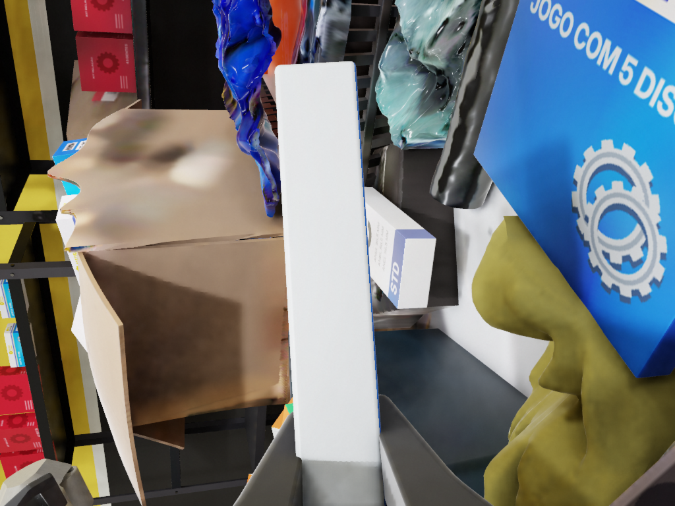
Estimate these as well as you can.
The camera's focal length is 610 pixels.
Comparing the blue bag at (239, 24) with pixel (656, 35), the object at greater depth is the blue bag at (239, 24).
The camera sees pixel (130, 393) at a depth of 58.8 cm.
Relative to the camera, pixel (429, 174) is deeper than pixel (653, 396) by 28.0 cm.
From where the picture was taken, the flat parts box at (331, 132) is about 9.4 cm away.
